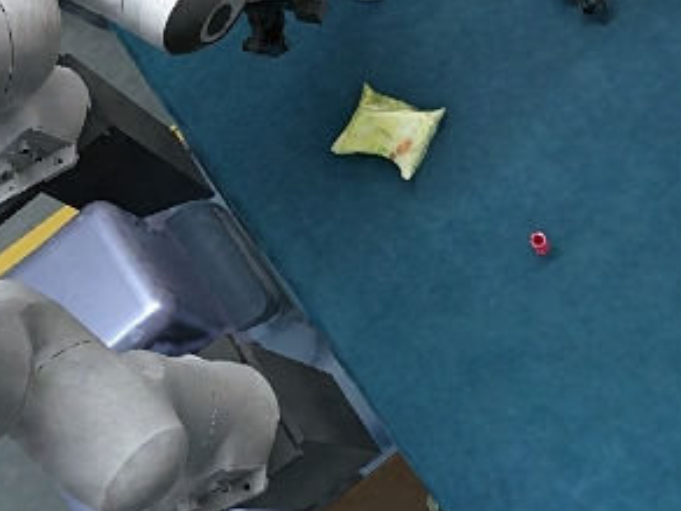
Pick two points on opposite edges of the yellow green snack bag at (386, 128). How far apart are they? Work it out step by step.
Real size ≈ 9.9 cm
Edge pixels: (352, 116), (428, 144)
Size in pixels = √((428 − 352)² + (144 − 116)²) = 81 px
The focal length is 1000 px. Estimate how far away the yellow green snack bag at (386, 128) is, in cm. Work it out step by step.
Depth = focal length × real size / size in pixels = 1000 × 9.9 / 81 = 122.2 cm
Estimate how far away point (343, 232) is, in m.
1.190
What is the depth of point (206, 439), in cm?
101.3
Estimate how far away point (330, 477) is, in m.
1.374
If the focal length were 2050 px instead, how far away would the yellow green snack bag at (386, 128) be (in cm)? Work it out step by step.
Depth = focal length × real size / size in pixels = 2050 × 9.9 / 81 = 250.6 cm
